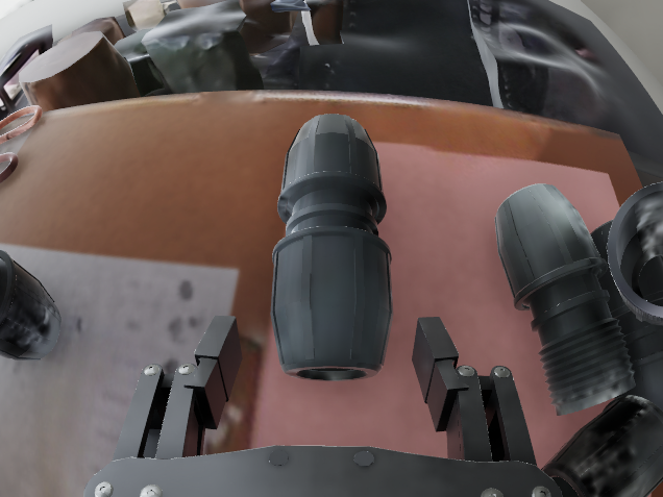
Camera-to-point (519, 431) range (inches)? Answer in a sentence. The camera is 2.6 inches from point (519, 431).
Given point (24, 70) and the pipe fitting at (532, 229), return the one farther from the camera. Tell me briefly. Probably point (24, 70).
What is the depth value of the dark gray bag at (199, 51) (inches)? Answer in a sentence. It's about 35.7 inches away.
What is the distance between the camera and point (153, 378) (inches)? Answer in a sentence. It's roughly 3.3 inches from the lens.
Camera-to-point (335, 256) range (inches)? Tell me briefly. About 4.6 inches.
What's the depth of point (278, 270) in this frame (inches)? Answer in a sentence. It's roughly 5.0 inches from the lens.
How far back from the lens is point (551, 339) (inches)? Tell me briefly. Roughly 4.7 inches.
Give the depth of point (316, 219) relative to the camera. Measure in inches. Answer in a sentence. Its depth is about 5.2 inches.
